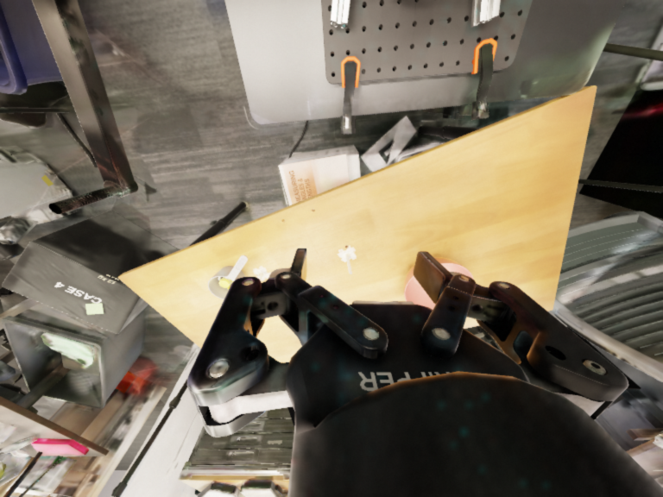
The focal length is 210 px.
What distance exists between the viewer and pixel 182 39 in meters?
0.90

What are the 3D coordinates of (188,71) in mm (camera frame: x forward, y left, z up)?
(960, 654, 812)

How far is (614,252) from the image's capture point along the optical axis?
70.3 cm

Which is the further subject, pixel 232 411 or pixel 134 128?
pixel 134 128

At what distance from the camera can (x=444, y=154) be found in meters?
0.43

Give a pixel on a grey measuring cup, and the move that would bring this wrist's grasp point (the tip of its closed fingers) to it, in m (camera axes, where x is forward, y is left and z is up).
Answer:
(237, 272), offset (0.360, 0.261, -0.057)

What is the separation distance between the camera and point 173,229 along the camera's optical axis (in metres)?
1.39

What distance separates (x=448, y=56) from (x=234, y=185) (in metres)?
1.17

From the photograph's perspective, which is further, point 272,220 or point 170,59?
point 170,59

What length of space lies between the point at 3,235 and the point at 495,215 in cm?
217.7

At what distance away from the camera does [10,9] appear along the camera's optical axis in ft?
1.64

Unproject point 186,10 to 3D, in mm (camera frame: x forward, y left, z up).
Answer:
(859, 596, 974)

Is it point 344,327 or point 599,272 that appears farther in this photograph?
point 599,272

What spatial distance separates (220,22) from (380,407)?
1.37 metres

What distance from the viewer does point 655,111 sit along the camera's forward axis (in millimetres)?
895

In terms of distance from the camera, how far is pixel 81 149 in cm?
114.5

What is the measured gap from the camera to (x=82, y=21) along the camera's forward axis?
0.21 m

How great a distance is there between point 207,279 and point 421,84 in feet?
2.30
